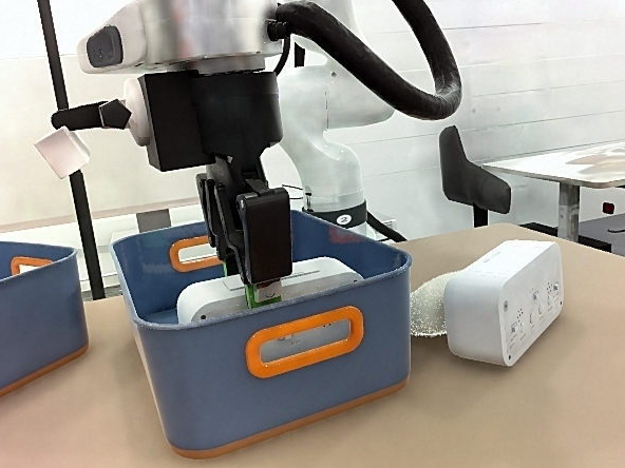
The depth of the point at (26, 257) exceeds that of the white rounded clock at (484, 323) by 171 mm.
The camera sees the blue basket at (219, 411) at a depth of 333 mm.
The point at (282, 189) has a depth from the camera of 314 mm.
